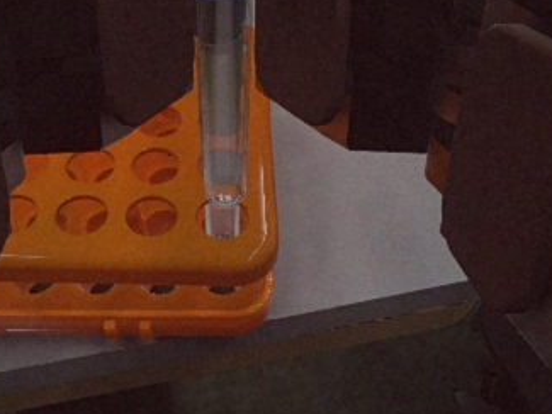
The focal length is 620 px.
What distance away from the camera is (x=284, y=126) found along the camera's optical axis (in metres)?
0.285

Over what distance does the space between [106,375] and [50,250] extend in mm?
70

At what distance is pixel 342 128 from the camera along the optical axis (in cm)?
11.3

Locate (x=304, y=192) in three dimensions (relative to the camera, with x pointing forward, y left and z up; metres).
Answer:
(0.260, -0.012, 0.006)

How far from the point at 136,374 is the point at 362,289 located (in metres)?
0.091

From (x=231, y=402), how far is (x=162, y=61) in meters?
0.740

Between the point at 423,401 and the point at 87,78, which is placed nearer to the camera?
the point at 87,78

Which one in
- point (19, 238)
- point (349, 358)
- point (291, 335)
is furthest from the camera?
point (349, 358)

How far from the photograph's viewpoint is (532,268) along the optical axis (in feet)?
0.212

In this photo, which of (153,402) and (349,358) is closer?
(153,402)

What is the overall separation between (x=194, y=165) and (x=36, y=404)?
0.114 meters

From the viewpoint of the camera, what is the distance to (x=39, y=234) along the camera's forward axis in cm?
18.2

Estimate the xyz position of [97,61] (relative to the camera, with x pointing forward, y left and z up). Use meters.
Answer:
(0.107, 0.032, 0.026)

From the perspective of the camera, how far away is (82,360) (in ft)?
0.690

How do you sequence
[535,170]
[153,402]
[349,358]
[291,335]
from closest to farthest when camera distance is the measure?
[535,170], [291,335], [153,402], [349,358]

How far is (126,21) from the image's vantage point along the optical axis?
0.104m

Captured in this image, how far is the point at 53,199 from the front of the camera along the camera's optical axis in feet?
0.627

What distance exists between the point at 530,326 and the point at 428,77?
50 millimetres

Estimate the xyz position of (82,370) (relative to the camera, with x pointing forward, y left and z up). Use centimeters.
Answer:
(21.6, 6.9, -5.9)

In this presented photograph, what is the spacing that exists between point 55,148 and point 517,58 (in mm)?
78

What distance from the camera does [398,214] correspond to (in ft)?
0.839

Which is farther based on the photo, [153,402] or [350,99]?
[153,402]

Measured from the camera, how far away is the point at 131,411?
784 mm
